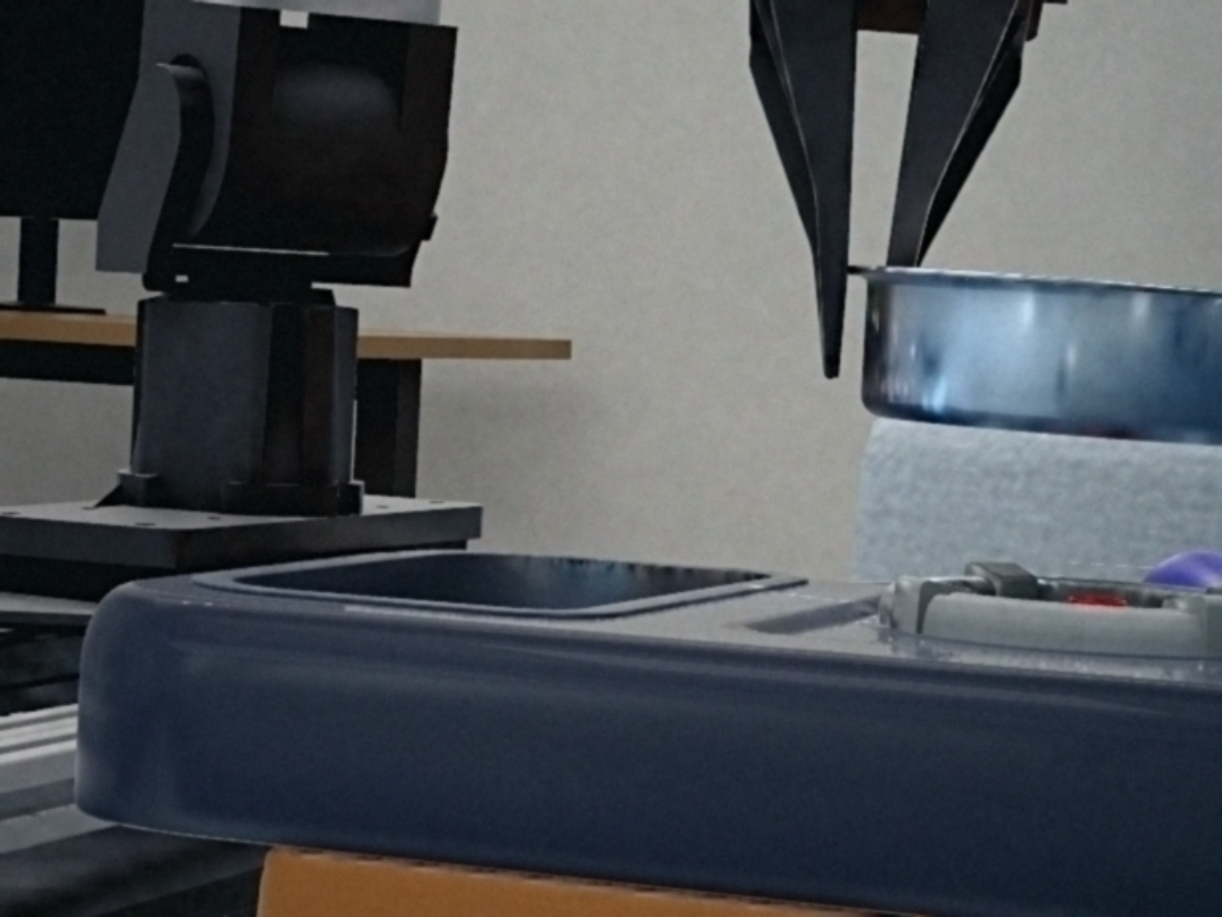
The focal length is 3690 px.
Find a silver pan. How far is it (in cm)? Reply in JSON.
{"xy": [1095, 384], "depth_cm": 71.4}
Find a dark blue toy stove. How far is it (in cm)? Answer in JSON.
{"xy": [708, 715], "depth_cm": 63.7}
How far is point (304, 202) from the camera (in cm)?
99.9
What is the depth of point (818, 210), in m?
0.742
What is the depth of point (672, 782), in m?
0.640
